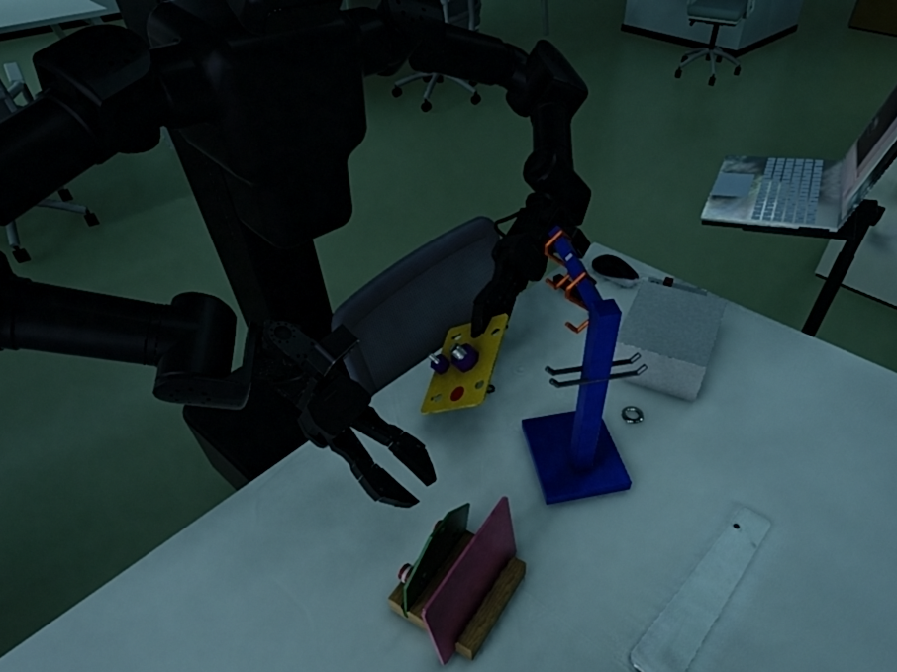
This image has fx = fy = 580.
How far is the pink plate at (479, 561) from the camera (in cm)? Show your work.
Physical span: about 17.1 cm
Opposite edges: (431, 641), (510, 515)
Span in the image = sqrt((510 - 431)^2 + (641 - 515)^2) = 149 px
Distance from the camera = focal length * physical span / span in the image = 580 * 17.1 / 149 = 66.6 cm
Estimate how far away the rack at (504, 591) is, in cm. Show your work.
Physical span: about 13.2 cm
Opposite edges: (462, 654), (521, 561)
Span in the image = sqrt((521 - 462)^2 + (654 - 561)^2) = 110 px
Distance from the camera = focal length * physical span / span in the image = 580 * 13.2 / 110 = 69.6 cm
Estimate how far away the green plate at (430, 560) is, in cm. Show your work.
Physical span: about 13.3 cm
Opposite edges: (403, 597), (468, 502)
Span in the image = sqrt((468 - 403)^2 + (597 - 502)^2) = 115 px
Distance from the camera = focal length * physical span / span in the image = 580 * 13.3 / 115 = 67.1 cm
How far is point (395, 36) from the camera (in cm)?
96.1
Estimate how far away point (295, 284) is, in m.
1.29
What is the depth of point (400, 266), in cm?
101.0
